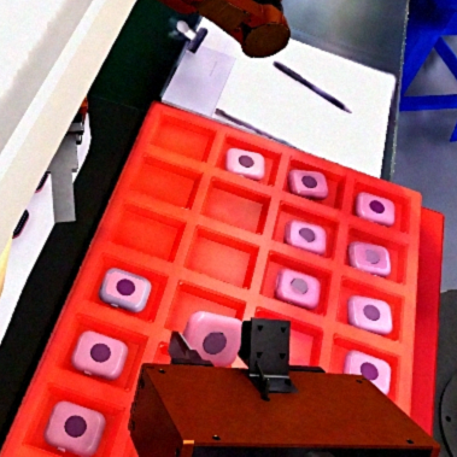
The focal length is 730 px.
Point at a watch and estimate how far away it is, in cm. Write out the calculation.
Pixel: (380, 258)
Opposite edges: (348, 255), (390, 263)
Size in pixels = sqrt((390 - 348)**2 + (263 - 255)**2) = 43 px
Physical size ~ 4.6 cm
Distance = focal length * physical size / size in pixels = 730 * 4.6 / 43 = 78.1 cm
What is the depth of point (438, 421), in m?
1.173
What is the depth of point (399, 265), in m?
0.791
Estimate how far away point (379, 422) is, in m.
0.420
